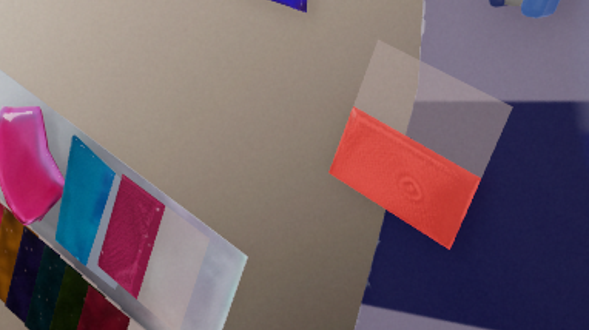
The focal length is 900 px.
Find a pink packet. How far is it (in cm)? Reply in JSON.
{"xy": [23, 142], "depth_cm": 53.7}
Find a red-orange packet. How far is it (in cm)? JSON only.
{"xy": [412, 170], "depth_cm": 37.0}
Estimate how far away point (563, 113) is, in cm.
33.2
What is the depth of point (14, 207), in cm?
54.0
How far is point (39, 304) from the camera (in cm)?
55.0
